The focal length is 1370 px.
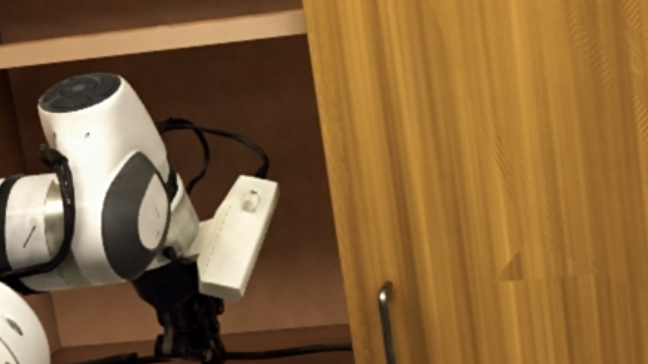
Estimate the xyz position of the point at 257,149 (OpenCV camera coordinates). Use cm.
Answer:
(-6.2, -3.1, 133.7)

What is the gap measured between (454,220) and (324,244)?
40.8cm

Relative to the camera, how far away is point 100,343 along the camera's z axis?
166.2 centimetres

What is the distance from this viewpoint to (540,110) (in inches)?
45.19

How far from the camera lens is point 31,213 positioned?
44.10 inches

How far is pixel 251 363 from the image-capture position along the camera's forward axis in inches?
57.90

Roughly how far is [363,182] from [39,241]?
27.4 cm

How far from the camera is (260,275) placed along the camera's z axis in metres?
1.598

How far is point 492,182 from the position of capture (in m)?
1.168

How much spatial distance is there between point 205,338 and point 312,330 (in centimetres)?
25.1

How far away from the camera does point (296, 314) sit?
1595 millimetres

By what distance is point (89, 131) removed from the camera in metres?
1.141

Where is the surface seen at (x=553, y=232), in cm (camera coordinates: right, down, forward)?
(19.6, 4.3, 116.2)

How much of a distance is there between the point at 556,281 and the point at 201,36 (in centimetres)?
38.3

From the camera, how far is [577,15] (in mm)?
1127

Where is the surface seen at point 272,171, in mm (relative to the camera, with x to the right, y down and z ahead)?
(-57, -11, 1573)
